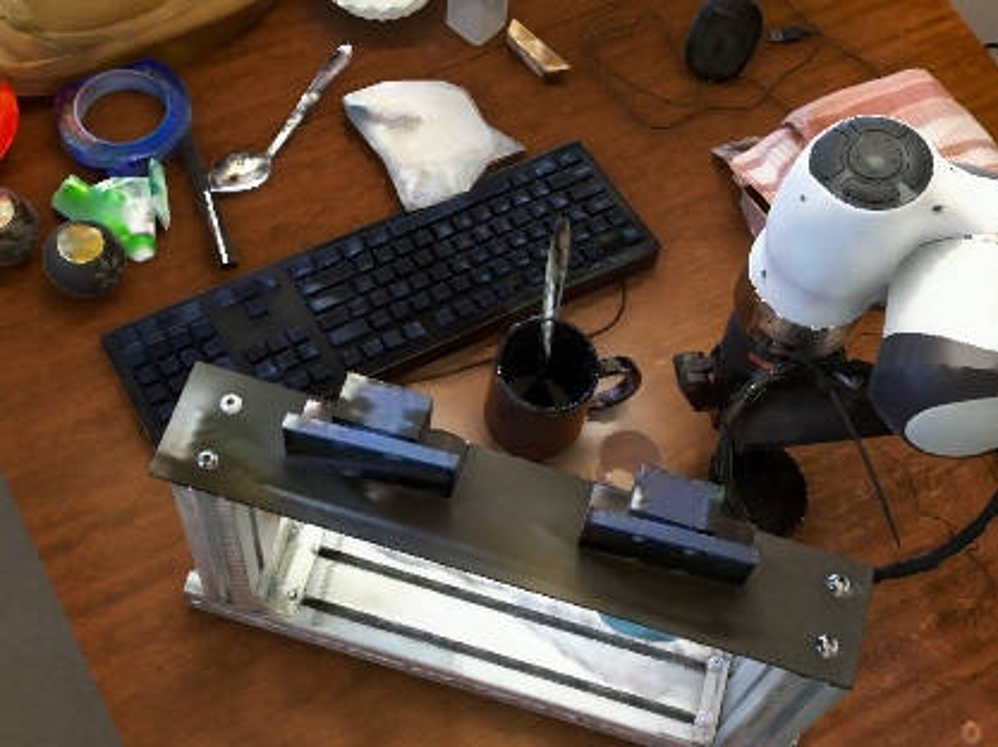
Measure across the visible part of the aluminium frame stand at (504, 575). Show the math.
Physical span ≈ 43.7 cm
Edges: (150, 466), (853, 682)
Span in pixels = √((853 - 150)² + (682 - 466)²) = 735 px
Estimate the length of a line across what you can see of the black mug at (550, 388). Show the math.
Physical span ≈ 9.1 cm
Edges: (502, 340), (583, 421)
Span in pixels = √((583 - 502)² + (421 - 340)²) = 115 px
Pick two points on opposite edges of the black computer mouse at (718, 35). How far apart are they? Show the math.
Physical span ≈ 6.5 cm
Edges: (691, 22), (753, 53)
Span in pixels = √((753 - 691)² + (53 - 22)²) = 69 px
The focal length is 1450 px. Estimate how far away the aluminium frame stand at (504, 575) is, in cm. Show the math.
Distance from the camera = focal length × physical span / span in pixels = 1450 × 43.7 / 735 = 86.2 cm
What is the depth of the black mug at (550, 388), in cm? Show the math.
Distance from the camera = focal length × physical span / span in pixels = 1450 × 9.1 / 115 = 114.7 cm
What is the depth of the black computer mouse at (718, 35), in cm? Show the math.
Distance from the camera = focal length × physical span / span in pixels = 1450 × 6.5 / 69 = 136.6 cm
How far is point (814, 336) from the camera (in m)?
0.962
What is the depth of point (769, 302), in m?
0.951
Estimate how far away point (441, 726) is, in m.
1.084
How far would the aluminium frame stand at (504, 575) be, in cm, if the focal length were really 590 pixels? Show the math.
Distance from the camera = focal length × physical span / span in pixels = 590 × 43.7 / 735 = 35.1 cm
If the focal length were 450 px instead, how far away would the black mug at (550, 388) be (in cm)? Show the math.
Distance from the camera = focal length × physical span / span in pixels = 450 × 9.1 / 115 = 35.6 cm
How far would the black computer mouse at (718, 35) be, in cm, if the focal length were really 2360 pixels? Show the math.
Distance from the camera = focal length × physical span / span in pixels = 2360 × 6.5 / 69 = 222.3 cm
